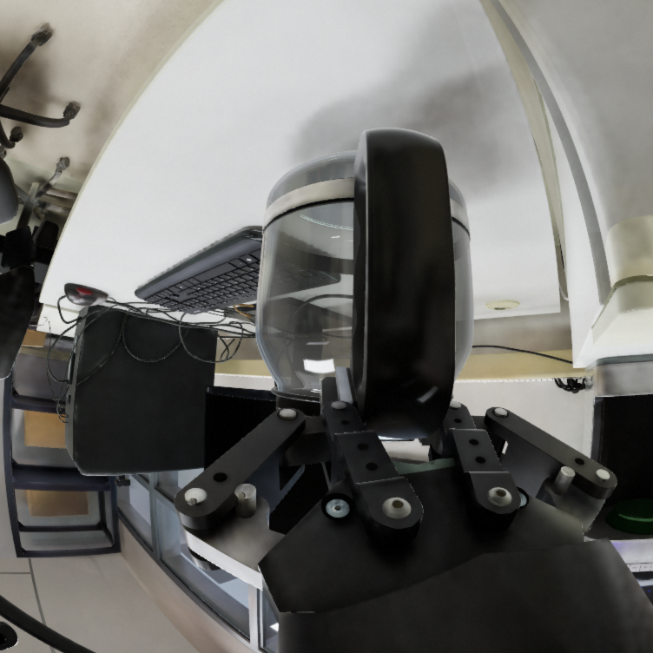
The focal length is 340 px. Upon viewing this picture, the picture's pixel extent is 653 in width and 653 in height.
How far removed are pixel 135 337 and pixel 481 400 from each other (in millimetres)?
955

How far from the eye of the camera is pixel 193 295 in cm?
58.3

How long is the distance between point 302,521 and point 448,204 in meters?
0.11

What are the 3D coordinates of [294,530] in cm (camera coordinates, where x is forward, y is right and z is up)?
(6.7, -0.7, -4.6)

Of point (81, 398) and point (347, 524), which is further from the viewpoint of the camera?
point (81, 398)

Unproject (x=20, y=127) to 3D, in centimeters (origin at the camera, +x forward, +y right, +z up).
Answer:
(79.2, -123.2, 80.3)

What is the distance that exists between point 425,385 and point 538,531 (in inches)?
2.24

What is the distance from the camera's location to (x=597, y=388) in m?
0.32

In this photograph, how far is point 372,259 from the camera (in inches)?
4.29

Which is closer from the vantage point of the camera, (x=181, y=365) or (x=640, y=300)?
(x=640, y=300)

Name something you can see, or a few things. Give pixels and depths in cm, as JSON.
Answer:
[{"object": "computer mouse", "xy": [81, 299], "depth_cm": 61.7}, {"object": "black keyboard", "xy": [235, 277], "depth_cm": 47.9}, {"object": "glass coffee carafe", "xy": [375, 207], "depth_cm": 11.1}, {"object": "seat", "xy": [61, 165], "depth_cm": 104.0}]

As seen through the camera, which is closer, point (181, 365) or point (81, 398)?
point (81, 398)

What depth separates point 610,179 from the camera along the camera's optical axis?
9.6cm

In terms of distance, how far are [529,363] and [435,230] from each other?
63.9 cm

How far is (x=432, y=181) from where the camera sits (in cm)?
11.2

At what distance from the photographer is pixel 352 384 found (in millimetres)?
143

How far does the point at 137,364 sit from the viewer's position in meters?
0.90

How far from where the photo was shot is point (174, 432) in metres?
0.97
